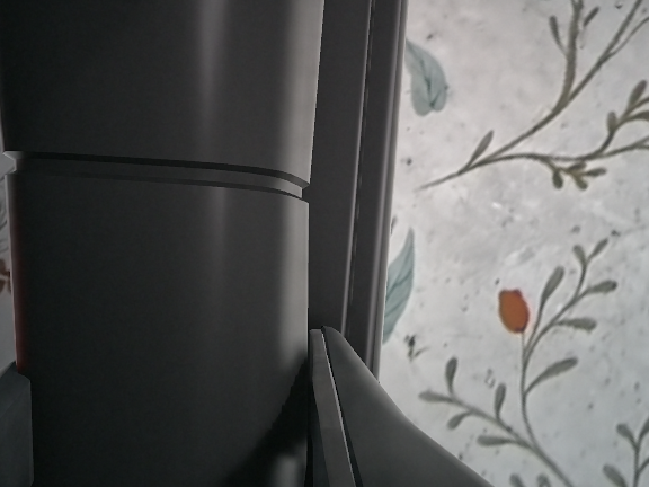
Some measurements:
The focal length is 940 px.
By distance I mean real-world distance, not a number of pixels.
**What's the length of the vector from the point at column 588, row 286 to the point at column 203, row 81? No need to be exact.**
18 cm

**What's the length of the vector from the point at column 107, row 453 to the point at column 195, row 441? No need to be exact.**
1 cm

**What's the length of the vector from the point at column 210, row 0 to the point at column 266, row 221? No need to be exact.**
2 cm

**Depth of the point at column 210, row 0 from the viewer? No need to be exact.**
8 cm

**Say the depth of the point at column 263, row 264. No need to be exact.**
8 cm

